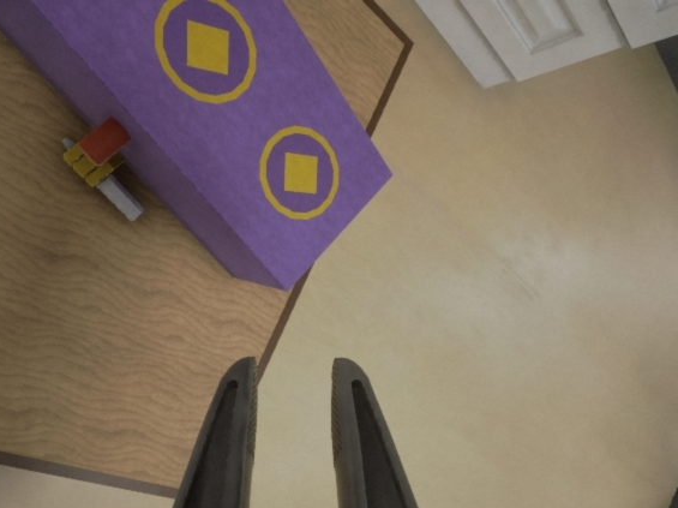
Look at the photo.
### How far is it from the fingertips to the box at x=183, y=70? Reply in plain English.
Measured from the fingertips, the box is 17.8 cm away.

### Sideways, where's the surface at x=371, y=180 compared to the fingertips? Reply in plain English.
For the fingers to line up with the surface at x=371, y=180, the hand should shift 5.1 cm to the right.

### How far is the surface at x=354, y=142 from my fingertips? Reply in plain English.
The gap from the gripper tips to the surface at x=354, y=142 is around 19.8 cm.

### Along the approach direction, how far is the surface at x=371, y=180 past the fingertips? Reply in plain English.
The surface at x=371, y=180 lies ahead of the gripper tips, along the gripper axis, by 18.5 cm.

